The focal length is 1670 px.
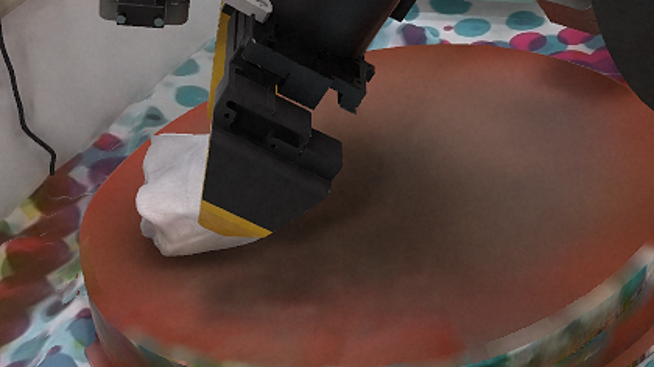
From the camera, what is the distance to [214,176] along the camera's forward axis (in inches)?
28.95

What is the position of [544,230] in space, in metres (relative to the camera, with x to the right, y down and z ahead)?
(0.103, 0.022, 0.789)

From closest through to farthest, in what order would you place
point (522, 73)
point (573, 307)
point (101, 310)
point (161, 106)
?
1. point (573, 307)
2. point (101, 310)
3. point (522, 73)
4. point (161, 106)

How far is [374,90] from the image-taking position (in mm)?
933

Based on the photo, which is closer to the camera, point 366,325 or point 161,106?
point 366,325

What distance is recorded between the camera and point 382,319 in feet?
2.468

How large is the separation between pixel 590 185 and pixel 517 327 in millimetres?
114

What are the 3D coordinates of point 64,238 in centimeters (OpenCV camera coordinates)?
(-14.6, 3.1, 92.5)

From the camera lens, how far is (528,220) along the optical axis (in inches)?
31.46

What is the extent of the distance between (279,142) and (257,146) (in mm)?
10

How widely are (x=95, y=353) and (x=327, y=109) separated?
0.197 metres

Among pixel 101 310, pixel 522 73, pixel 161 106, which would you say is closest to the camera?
pixel 101 310

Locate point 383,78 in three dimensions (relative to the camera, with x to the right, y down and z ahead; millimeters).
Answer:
(32, -60, 944)

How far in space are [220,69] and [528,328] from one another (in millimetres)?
219

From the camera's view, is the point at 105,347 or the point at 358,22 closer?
the point at 358,22

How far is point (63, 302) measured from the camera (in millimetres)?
866

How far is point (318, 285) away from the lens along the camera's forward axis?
78.3cm

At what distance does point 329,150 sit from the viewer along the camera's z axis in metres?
0.742

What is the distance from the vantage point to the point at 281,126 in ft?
2.414

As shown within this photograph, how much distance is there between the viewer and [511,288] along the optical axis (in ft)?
2.477

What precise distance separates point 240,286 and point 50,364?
0.108m

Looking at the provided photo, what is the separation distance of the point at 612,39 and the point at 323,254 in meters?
0.330

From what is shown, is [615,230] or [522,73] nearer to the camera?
[615,230]
